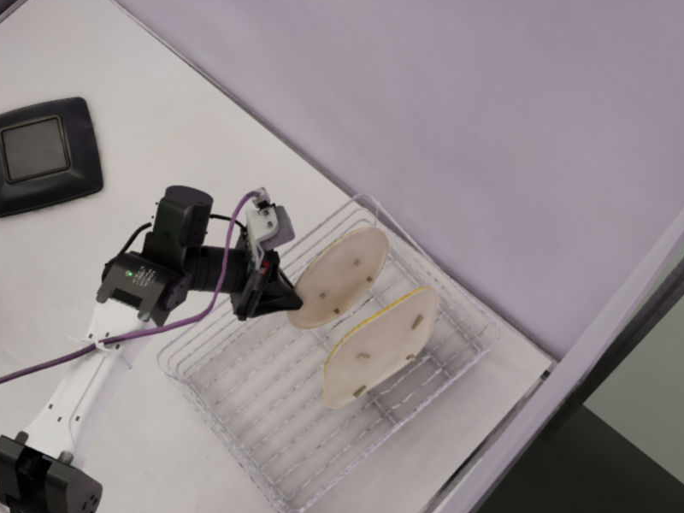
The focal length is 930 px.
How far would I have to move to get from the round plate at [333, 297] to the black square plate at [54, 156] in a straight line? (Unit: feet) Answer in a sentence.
The distance of the round plate at [333, 297] from the black square plate at [54, 156] is about 1.9 feet.
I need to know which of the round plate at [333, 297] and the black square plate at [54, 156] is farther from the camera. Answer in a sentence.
Comparing the black square plate at [54, 156] and the round plate at [333, 297], the more distant object is the black square plate.
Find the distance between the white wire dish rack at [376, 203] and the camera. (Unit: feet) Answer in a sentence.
The scene depth at the white wire dish rack at [376, 203] is 4.6 feet.
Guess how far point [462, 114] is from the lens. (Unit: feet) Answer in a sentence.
The camera is separated from point [462, 114] by 3.5 feet.
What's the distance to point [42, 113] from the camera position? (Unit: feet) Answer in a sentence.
From the lens, point [42, 113] is about 5.2 feet away.
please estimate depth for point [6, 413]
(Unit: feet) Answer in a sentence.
The image puts point [6, 413] at a depth of 4.7 feet.
